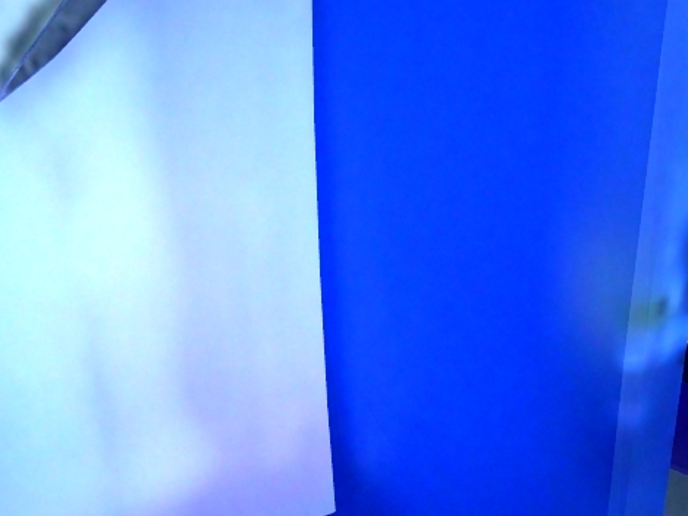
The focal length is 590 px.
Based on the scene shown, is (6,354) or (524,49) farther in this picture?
(6,354)

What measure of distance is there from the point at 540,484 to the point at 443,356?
0.041 m

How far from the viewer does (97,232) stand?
171 millimetres

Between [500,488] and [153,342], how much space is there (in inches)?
4.47

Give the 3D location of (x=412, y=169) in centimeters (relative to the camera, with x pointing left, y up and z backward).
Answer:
(-1.9, 2.5, -16.7)

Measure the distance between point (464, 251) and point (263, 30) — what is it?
0.298 ft

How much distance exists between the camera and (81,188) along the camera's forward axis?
16.6cm

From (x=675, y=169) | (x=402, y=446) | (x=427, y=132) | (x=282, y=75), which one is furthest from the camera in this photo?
(x=402, y=446)

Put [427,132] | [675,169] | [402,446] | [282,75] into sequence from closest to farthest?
[675,169] < [427,132] < [282,75] < [402,446]

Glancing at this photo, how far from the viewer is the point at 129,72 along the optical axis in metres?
0.163

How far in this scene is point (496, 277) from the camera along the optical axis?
150mm

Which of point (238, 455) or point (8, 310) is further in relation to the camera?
point (238, 455)

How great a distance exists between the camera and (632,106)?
0.366 feet

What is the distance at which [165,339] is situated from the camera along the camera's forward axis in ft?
0.627

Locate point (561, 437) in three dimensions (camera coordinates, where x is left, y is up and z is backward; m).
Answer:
(-0.051, -0.042, -0.145)

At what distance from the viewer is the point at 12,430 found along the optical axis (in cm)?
17.7

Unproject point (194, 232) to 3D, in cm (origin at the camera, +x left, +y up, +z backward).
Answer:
(4.8, 0.8, -18.5)

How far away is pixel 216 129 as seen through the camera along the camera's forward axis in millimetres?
179

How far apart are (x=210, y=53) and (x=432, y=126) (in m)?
0.070

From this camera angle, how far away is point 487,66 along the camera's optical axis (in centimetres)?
13.6

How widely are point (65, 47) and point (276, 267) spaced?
0.310ft

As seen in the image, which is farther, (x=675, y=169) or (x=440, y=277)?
(x=440, y=277)

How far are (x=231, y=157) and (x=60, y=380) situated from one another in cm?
8.9
